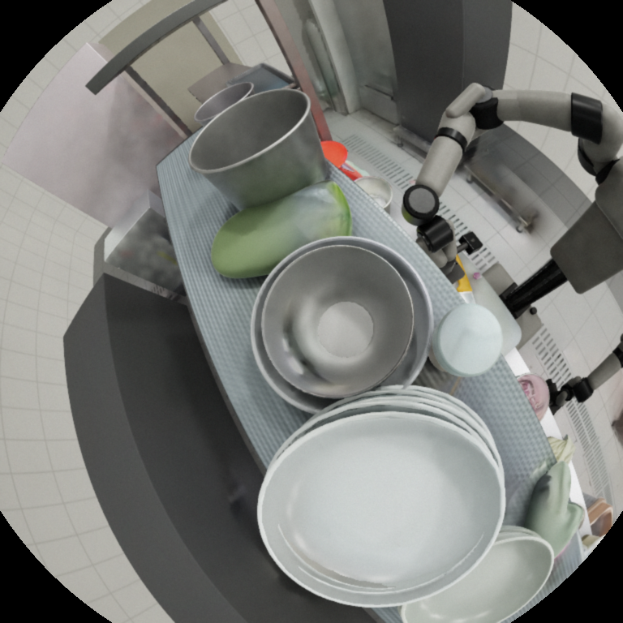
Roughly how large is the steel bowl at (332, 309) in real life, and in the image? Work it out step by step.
True size ~ 13.1 cm
Edge pixels: (282, 377), (393, 266)
Size in the image = sqrt((393 - 282)**2 + (377 - 266)**2) = 157 px
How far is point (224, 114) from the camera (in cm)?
27.0
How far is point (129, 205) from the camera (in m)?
1.306
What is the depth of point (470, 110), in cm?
31.0
